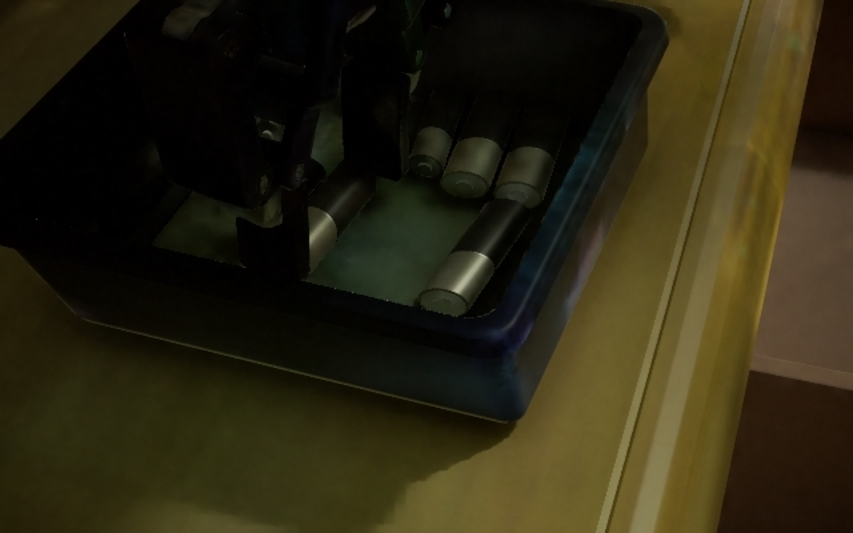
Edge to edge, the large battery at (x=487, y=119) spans 1.6 centimeters.
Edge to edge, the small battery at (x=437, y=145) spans 1.2 centimeters.
